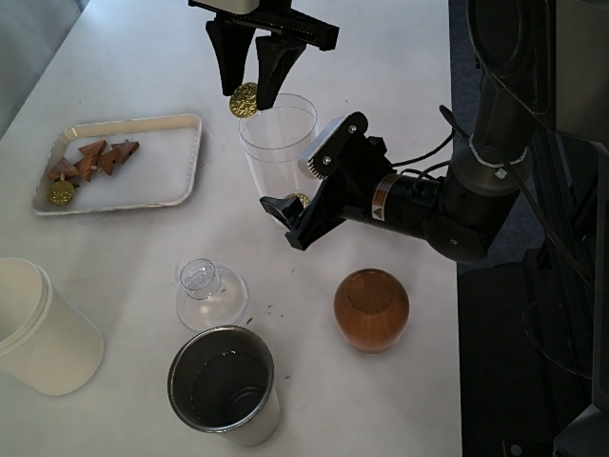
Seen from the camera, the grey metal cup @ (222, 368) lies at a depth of 46.3 cm.
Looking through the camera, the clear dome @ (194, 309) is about 54.2 cm away.
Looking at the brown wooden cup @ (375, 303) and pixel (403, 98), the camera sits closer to the brown wooden cup @ (375, 303).
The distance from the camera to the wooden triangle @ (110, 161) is 72.9 cm.
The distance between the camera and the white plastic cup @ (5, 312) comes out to 53.5 cm.
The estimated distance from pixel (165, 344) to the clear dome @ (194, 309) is 6.9 cm.
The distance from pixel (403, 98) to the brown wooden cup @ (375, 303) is 38.5 cm.
